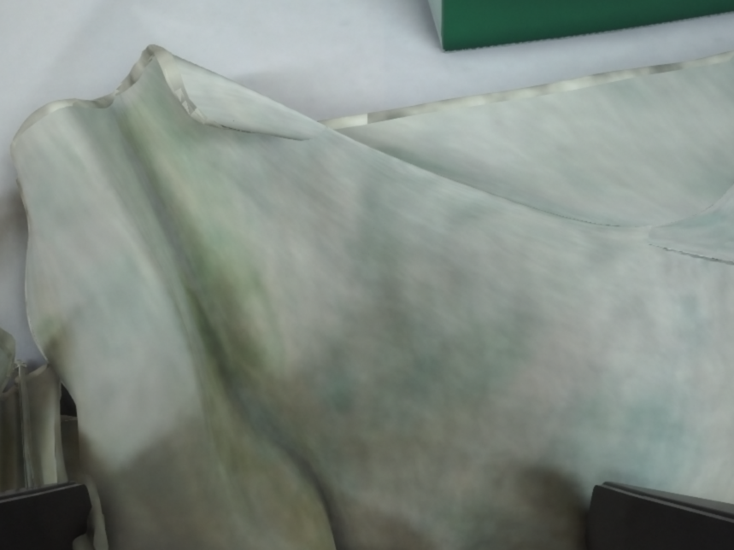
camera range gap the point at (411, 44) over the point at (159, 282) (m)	0.061
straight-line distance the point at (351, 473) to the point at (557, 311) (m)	0.044
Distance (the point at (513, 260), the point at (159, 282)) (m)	0.062
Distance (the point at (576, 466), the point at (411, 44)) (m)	0.120
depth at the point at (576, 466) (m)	0.132
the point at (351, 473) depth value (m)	0.145
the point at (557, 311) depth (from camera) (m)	0.140
